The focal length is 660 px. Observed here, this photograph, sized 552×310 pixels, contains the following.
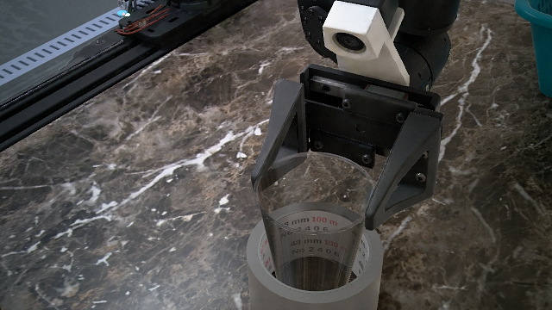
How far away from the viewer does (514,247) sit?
523 mm

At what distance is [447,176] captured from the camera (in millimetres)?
591

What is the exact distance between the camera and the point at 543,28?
618 mm

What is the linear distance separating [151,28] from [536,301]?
1.697 feet

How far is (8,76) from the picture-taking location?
72.8 cm

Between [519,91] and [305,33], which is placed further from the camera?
[519,91]

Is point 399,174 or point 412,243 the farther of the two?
point 412,243

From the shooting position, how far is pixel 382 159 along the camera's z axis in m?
0.610

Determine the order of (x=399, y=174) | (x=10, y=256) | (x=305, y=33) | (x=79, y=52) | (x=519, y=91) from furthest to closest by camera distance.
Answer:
(x=79, y=52), (x=519, y=91), (x=305, y=33), (x=10, y=256), (x=399, y=174)

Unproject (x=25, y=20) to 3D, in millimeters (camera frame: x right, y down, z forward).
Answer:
(-316, -170, 831)

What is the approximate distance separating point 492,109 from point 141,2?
47.5 cm

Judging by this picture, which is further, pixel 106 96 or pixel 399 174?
pixel 106 96

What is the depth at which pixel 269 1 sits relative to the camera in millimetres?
868

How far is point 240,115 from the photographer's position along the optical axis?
669 millimetres

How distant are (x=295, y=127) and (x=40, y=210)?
0.811 feet

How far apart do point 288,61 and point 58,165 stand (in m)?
0.281

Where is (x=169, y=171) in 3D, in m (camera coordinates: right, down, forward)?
(-0.098, 0.015, 0.604)

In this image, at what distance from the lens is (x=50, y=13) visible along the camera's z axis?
84.4cm

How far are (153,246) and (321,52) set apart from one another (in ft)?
0.721

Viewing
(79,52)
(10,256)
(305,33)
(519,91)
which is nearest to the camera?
(10,256)

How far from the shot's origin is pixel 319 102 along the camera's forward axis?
49.2cm

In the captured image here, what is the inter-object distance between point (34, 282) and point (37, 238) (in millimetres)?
48

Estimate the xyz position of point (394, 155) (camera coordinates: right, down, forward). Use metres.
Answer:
(0.074, 0.000, 0.413)
